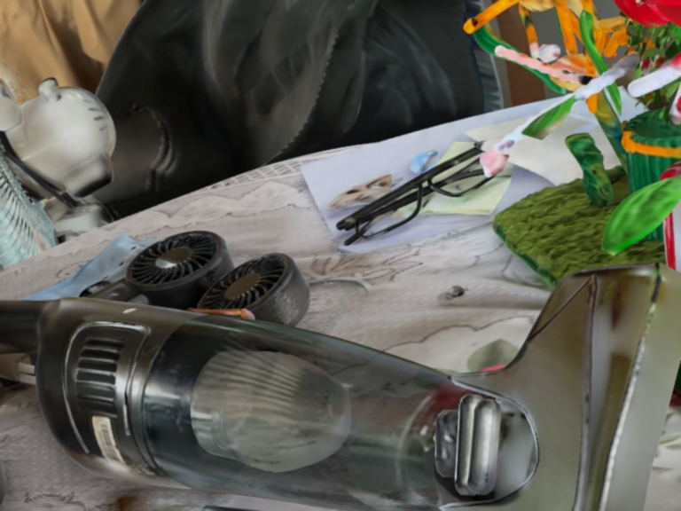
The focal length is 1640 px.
Q: Estimate depth: the black eyeglasses at pixel (451, 173). A rough figure will do.
A: Approximately 4 feet.
Q: Which is closer to the camera if you compare the small beige scrap at pixel (368, 190) and the long dark appliance at pixel (88, 382)?
A: The long dark appliance.
Q: How far away does pixel (347, 1) sit from the point where this was shot? A rough figure will do.
A: Approximately 5 feet.
Q: From where this photo was taken, how far away is pixel (602, 389)? A rough figure will do.
A: Approximately 3 feet.
